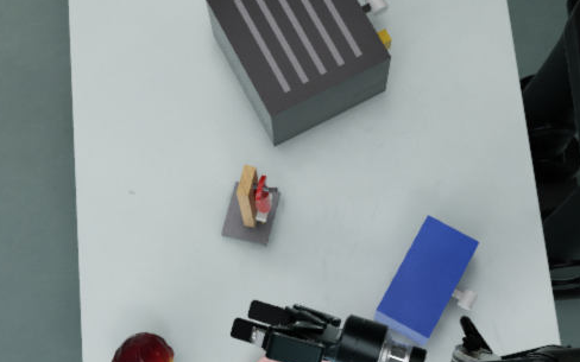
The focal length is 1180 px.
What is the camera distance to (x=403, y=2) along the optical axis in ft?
5.306

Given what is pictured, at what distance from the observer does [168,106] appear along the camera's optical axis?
5.197ft

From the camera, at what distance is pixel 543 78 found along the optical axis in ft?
6.028

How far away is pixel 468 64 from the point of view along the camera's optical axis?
1.591 m

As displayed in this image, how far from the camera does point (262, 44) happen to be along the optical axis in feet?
4.820

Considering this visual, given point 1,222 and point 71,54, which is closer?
point 71,54

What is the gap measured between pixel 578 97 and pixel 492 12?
0.544 feet

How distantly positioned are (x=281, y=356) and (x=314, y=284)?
10.97 inches

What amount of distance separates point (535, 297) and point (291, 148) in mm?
370

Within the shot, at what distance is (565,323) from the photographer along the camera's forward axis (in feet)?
7.301

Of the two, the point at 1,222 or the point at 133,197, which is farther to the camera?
the point at 1,222

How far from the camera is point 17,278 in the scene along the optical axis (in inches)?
89.44

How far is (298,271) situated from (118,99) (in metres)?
0.336

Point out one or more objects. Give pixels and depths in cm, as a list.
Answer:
- dark red pomegranate [144, 359]: 141.8 cm
- tool stand [238, 211]: 153.0 cm
- dark grey box [295, 21]: 147.6 cm

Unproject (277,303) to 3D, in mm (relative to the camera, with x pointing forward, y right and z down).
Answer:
(1510, -16, 155)

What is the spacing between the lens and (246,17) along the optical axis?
147.9 centimetres

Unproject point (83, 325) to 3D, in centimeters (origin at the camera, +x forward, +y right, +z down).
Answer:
(150.8, -25.9, 18.2)
